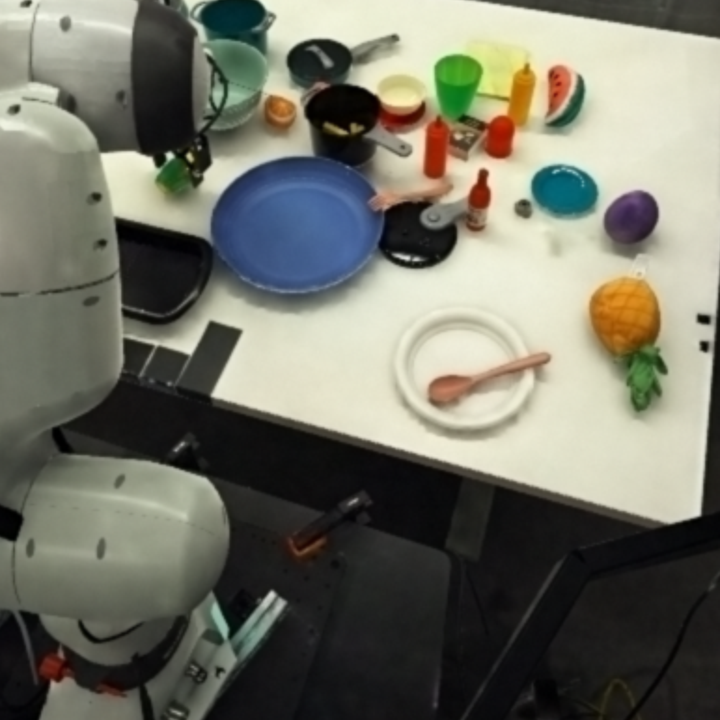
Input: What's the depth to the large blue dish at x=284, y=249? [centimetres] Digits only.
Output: 112.0
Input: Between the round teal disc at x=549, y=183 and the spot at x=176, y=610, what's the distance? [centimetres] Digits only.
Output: 87.8
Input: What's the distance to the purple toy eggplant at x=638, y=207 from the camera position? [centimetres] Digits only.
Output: 107.4
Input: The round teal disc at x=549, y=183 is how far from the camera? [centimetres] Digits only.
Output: 117.9
